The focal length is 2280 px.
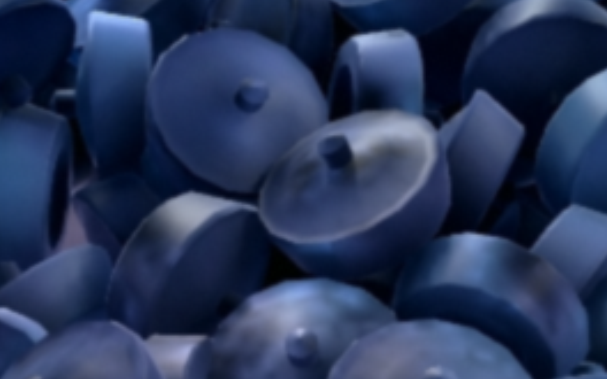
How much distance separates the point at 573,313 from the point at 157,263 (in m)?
0.058

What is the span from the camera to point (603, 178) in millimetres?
340

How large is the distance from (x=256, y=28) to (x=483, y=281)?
73mm

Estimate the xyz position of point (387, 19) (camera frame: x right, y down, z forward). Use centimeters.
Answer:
(1.3, -2.7, 36.0)

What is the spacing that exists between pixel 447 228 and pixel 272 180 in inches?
1.07

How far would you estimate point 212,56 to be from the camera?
1.121 feet

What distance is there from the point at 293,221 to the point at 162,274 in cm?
2.0

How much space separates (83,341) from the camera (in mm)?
299

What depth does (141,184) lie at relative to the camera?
13.83 inches

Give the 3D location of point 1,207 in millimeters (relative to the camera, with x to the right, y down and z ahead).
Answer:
(-45, 3, 339)

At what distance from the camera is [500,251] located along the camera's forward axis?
31.2 cm

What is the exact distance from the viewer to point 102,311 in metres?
0.334

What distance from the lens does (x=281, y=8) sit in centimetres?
36.1

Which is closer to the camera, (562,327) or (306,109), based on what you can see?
(562,327)

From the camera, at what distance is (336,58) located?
1.197ft

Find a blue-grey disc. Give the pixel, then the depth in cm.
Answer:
(387, 207), 31.7 cm

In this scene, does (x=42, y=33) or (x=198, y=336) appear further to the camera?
(x=42, y=33)
